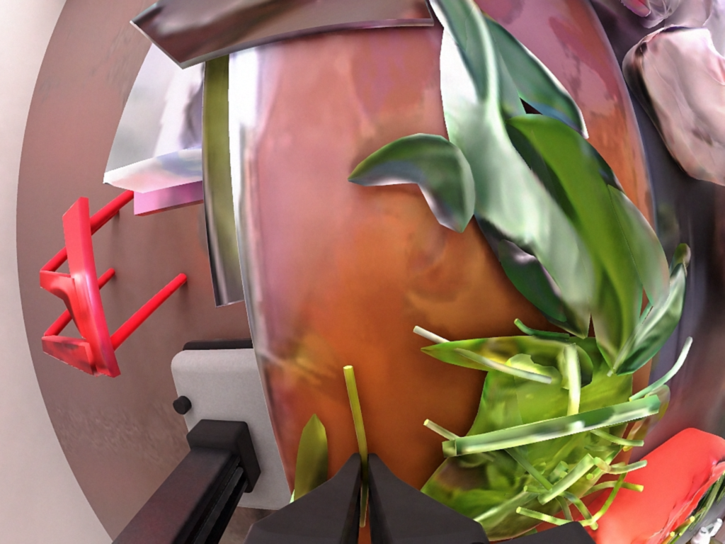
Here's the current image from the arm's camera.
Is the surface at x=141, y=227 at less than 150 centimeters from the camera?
yes
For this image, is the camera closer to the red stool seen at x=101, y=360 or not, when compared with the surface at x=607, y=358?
no
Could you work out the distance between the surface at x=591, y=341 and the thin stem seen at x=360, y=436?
They're about 9.9 centimeters apart.
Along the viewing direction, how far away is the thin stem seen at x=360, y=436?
11.1 centimeters, roughly.
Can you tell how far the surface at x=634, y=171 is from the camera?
It's about 10.8 centimeters away.
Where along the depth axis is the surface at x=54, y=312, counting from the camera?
Depth: 83.2 centimeters.
